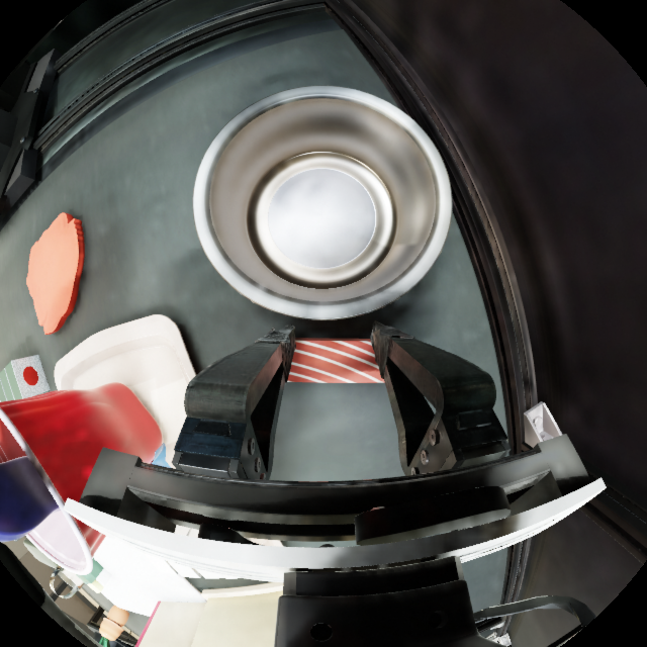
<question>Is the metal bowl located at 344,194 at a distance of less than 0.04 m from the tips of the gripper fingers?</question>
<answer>no</answer>
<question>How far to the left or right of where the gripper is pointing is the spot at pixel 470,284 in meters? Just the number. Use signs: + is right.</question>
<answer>0.093</answer>
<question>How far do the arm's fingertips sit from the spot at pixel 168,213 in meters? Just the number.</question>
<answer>0.134</answer>
